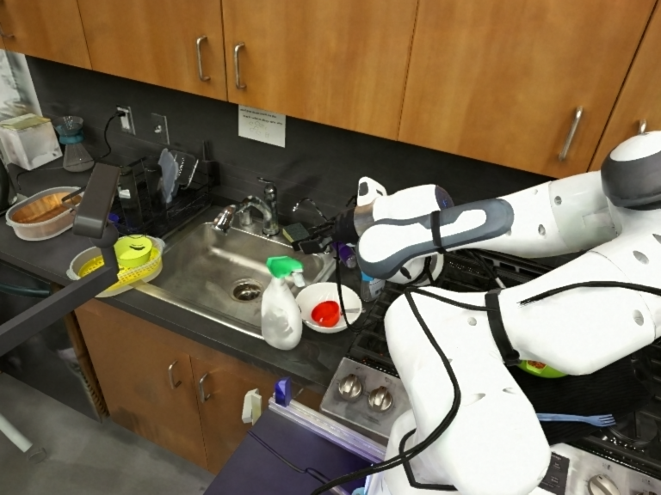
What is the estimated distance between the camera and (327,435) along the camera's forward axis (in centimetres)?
85.2

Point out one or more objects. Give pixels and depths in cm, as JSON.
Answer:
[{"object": "cabinet door", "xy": [169, 410], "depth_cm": 164.0}, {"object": "drying rack", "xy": [174, 201], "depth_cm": 176.3}, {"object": "translucent tub", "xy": [154, 269], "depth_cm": 141.4}, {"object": "red cup", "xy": [330, 316], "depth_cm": 132.2}]

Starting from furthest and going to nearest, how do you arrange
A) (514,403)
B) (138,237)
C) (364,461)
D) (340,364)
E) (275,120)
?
1. (275,120)
2. (138,237)
3. (340,364)
4. (364,461)
5. (514,403)

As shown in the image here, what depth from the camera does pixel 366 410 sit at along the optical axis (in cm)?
104.5

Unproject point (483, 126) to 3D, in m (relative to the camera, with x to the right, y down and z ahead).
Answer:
(0.315, -0.249, 1.001)

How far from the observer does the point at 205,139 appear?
5.578 feet

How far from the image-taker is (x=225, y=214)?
1376mm

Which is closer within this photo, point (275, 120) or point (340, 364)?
point (340, 364)

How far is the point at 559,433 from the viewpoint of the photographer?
969mm

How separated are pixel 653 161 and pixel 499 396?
0.30 metres

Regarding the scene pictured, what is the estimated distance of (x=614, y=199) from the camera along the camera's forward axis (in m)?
0.54

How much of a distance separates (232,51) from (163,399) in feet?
3.69

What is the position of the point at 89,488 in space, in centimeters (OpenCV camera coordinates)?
(-88.4, 88.4, 177.7)

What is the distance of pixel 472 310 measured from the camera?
0.52 m

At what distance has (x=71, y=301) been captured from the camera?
25.71 inches

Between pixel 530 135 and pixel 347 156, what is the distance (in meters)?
0.65

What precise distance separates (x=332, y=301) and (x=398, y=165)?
46.3 cm

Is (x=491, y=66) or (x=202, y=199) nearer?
(x=491, y=66)
